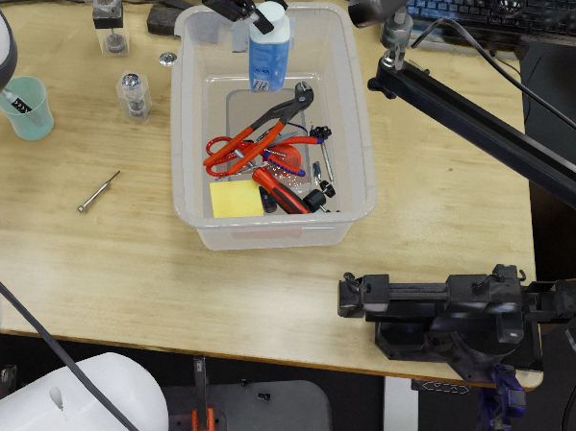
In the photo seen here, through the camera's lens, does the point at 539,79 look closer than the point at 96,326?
No

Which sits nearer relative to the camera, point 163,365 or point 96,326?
point 96,326

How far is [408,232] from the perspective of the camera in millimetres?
1115

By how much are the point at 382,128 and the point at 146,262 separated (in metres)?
0.45

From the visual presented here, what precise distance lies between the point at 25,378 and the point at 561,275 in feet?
4.38

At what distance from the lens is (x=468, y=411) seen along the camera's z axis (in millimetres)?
1778

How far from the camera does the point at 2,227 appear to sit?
1093mm

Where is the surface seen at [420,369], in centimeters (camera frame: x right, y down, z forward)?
(18.4, 21.3, 100.9)

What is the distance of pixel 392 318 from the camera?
38.12 inches

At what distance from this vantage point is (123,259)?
1.07 m

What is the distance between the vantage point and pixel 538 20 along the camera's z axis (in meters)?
1.26

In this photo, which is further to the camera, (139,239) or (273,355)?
(139,239)

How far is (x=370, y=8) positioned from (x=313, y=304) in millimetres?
507

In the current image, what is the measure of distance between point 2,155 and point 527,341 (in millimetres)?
846

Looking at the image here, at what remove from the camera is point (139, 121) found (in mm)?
1199

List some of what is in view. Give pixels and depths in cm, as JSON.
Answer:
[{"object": "red handled pliers", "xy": [286, 110], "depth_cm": 119.0}]

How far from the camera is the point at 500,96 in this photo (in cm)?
125.3

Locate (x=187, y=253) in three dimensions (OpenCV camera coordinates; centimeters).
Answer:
(-14.9, 5.7, 108.3)
